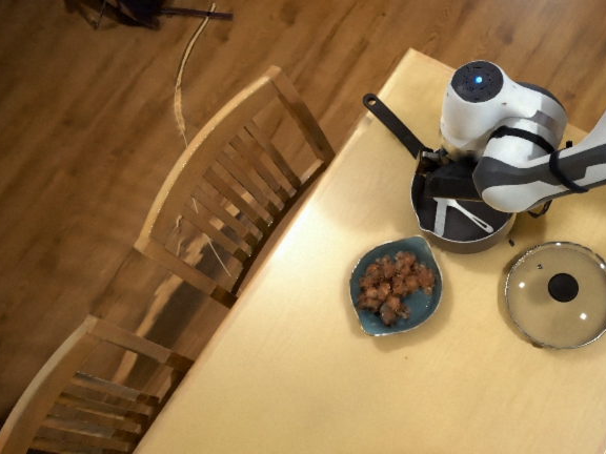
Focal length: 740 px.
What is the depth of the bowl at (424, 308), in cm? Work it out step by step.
Actual size ≈ 18.2 cm
Edges: (350, 302), (440, 272)
Apparent size = √((440 − 350)² + (302 − 272)²) = 95 px
Distance from the camera = focal length × actual size / apparent size = 740 × 18.2 / 95 = 141.8 cm
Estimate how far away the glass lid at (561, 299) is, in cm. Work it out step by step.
Actual size ≈ 20.7 cm
Edges: (561, 240), (561, 349)
Apparent size = 349 − 240 = 109 px
Distance from the camera = focal length × actual size / apparent size = 740 × 20.7 / 109 = 140.5 cm
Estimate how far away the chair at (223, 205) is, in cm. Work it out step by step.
Actual size ≈ 46.8 cm
Edges: (176, 275), (299, 95)
Apparent size = √((299 − 176)² + (275 − 95)²) = 218 px
Distance from the camera = focal length × actual size / apparent size = 740 × 46.8 / 218 = 158.9 cm
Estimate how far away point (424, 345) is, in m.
1.409
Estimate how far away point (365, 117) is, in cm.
158.4
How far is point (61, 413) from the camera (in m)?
2.257
